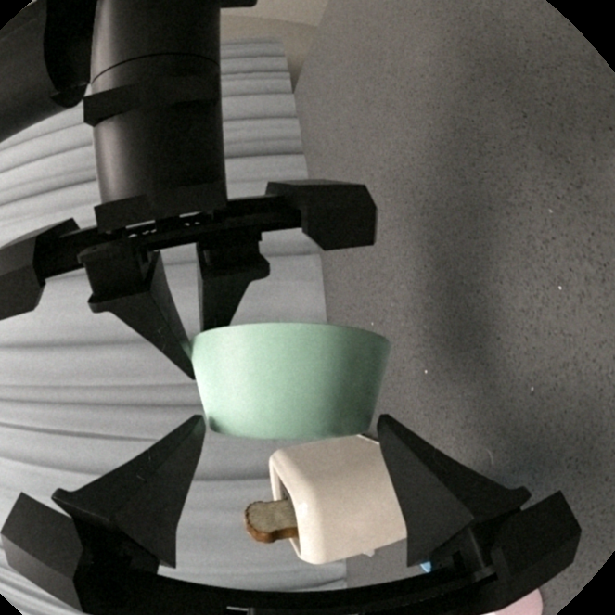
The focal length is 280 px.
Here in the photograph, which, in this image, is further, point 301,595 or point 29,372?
point 29,372

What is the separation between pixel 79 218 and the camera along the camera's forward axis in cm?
52.9

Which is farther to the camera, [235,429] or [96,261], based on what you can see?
[235,429]

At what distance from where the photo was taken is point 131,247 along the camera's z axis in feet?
0.291

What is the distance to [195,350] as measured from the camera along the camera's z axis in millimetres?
124

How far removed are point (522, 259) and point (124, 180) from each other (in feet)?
0.837

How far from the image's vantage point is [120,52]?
50 mm

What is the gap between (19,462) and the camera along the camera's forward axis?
0.352 meters

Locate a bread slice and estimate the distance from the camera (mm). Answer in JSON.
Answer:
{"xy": [269, 525], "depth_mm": 278}

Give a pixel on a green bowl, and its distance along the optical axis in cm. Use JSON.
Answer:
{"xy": [347, 377], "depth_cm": 11.1}

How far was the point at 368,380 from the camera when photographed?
11.9 centimetres

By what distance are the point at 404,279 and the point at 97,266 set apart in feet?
1.045

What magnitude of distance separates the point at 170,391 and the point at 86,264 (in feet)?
1.654

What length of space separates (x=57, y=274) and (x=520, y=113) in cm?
32.8

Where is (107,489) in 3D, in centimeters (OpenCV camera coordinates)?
(-6.1, 5.6, 5.6)

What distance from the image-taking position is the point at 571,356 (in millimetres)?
133

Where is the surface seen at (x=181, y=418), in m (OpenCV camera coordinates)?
(-0.256, 0.229, 0.497)

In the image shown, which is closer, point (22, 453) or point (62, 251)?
point (62, 251)

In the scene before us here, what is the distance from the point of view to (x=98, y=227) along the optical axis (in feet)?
0.246
